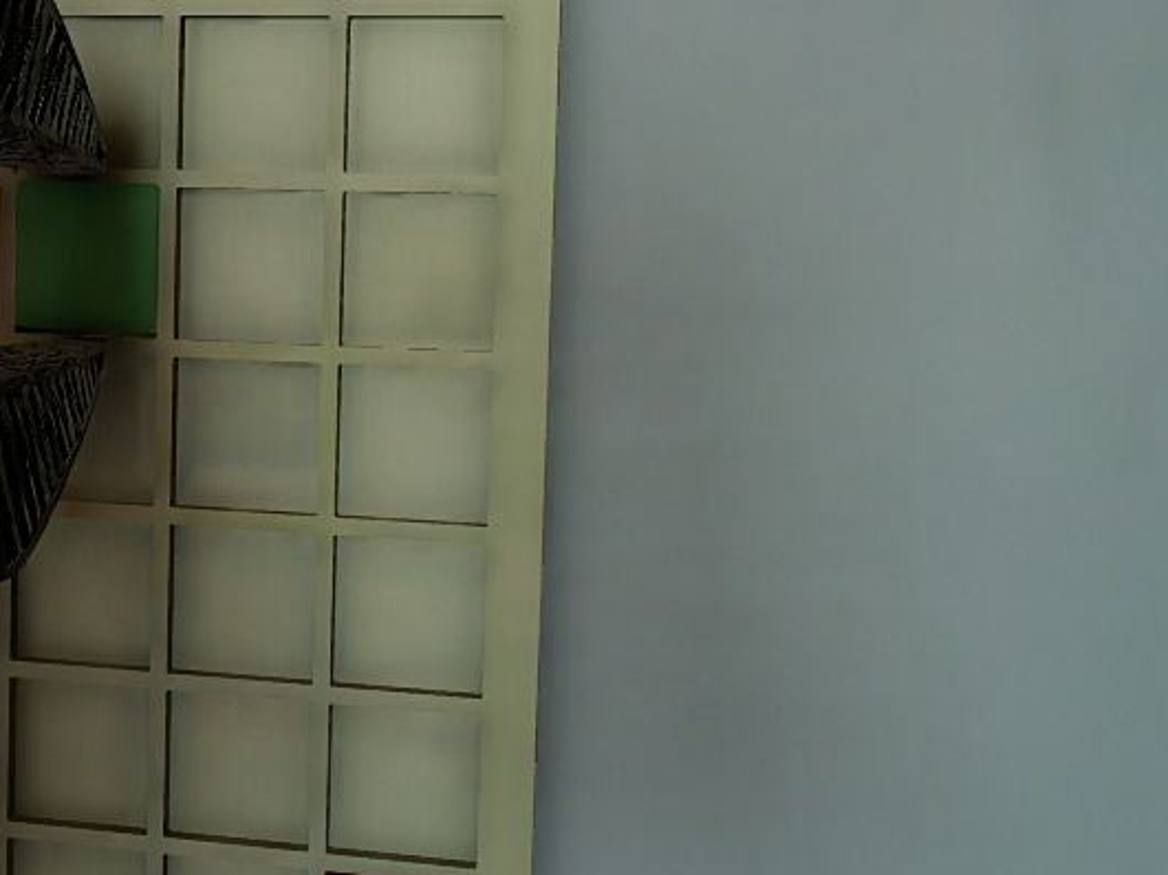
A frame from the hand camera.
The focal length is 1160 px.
- the green tile located at (65,243) width: 26 mm
